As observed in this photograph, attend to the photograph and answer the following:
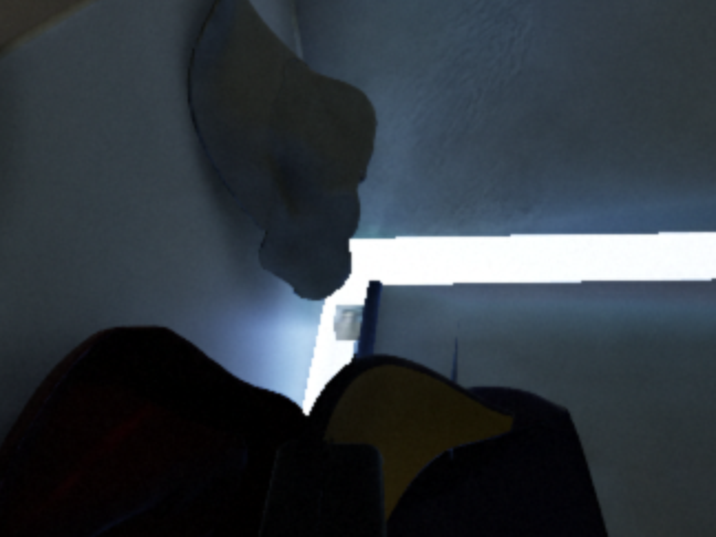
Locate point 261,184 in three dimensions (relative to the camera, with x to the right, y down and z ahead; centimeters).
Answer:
(-6.1, -5.3, 44.9)

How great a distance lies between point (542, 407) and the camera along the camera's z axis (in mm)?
232

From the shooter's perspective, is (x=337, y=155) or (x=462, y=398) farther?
(x=337, y=155)

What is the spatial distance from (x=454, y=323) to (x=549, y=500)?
1.536 ft

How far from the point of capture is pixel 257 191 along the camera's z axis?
44.8 cm

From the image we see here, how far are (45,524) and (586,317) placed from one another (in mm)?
598

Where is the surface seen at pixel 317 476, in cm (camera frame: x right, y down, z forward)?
(-0.5, 2.4, 8.5)

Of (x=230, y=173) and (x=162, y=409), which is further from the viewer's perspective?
(x=230, y=173)

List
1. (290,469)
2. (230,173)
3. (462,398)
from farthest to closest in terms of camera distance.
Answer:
(230,173)
(462,398)
(290,469)

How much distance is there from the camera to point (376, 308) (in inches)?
30.33

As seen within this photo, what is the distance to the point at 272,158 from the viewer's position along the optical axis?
0.455 metres

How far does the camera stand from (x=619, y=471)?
0.559 metres

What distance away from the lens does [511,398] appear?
235mm

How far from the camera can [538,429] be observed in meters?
0.269

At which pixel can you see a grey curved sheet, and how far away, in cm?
(283,173), 46.5 cm

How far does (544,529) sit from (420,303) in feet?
1.665

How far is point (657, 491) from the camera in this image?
539 mm

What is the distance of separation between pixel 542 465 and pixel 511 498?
0.059 feet
